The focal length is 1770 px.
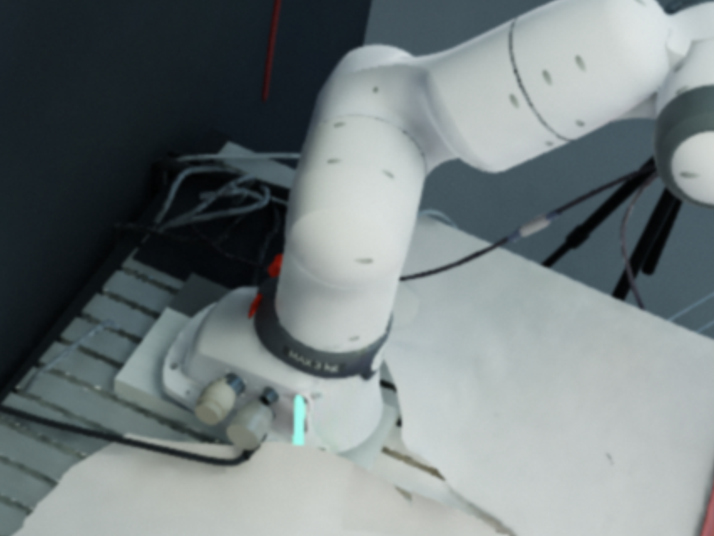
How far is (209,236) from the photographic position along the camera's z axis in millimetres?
1974

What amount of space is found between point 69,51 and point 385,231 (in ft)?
1.306

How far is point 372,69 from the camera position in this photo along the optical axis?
5.048ft

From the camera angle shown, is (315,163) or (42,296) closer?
(315,163)

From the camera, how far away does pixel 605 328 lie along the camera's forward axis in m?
1.970

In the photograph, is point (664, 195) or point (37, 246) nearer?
point (37, 246)

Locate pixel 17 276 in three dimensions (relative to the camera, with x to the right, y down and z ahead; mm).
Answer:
(-336, 9, 1777)

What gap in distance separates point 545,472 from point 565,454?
0.116ft

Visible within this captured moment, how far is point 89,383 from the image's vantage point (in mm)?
1814

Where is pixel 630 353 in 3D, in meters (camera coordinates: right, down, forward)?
(0.304, 0.095, 1.950)

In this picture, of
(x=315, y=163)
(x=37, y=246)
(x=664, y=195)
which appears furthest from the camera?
(x=664, y=195)

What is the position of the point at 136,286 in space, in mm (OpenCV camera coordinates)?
(-235, 20, 1911)

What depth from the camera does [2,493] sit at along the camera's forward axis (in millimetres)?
1709

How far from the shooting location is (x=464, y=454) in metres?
1.817

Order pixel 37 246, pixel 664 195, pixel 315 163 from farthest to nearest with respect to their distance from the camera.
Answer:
pixel 664 195 → pixel 37 246 → pixel 315 163

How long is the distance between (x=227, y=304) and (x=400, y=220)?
0.343 meters

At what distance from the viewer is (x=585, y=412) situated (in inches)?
74.12

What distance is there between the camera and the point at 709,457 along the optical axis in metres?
1.865

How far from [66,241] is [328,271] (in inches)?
19.04

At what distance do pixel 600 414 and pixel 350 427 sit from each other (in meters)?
0.302

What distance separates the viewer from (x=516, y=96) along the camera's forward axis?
1412 millimetres

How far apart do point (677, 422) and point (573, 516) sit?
18.6 cm
